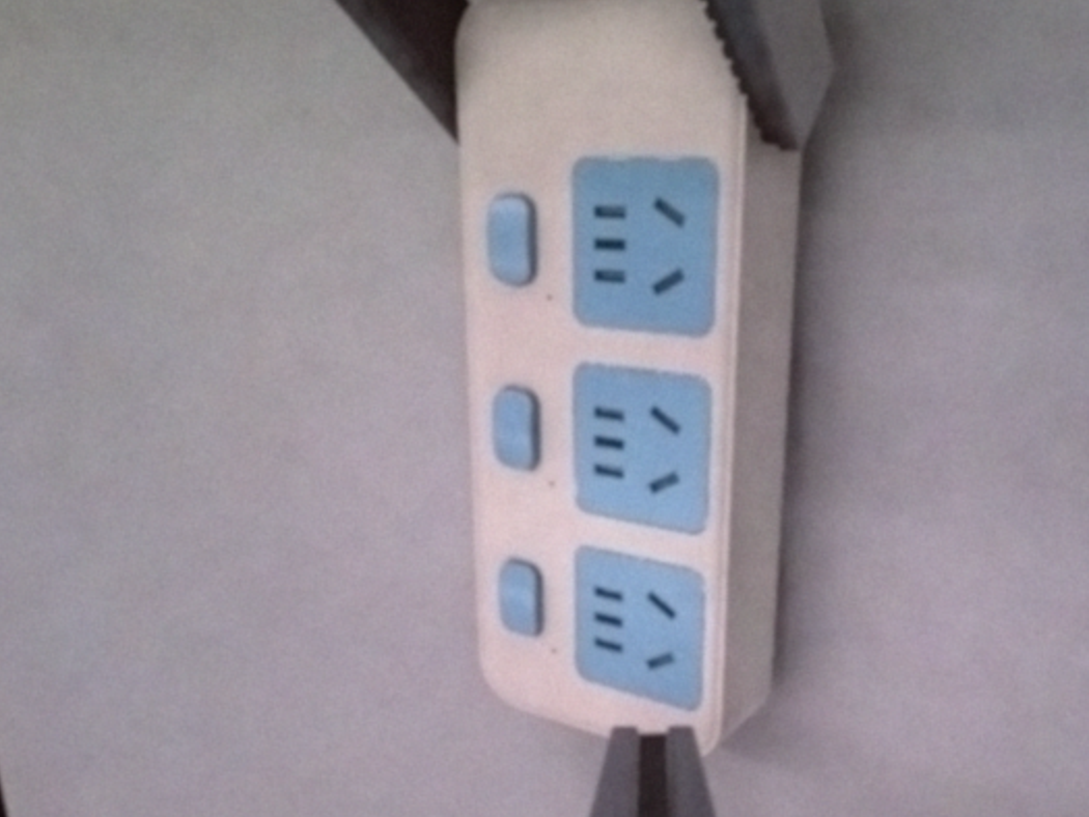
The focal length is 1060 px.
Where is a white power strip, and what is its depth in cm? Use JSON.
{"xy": [629, 498], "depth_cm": 23.1}
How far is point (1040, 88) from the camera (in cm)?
20.1
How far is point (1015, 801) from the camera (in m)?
0.243
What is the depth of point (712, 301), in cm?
20.8
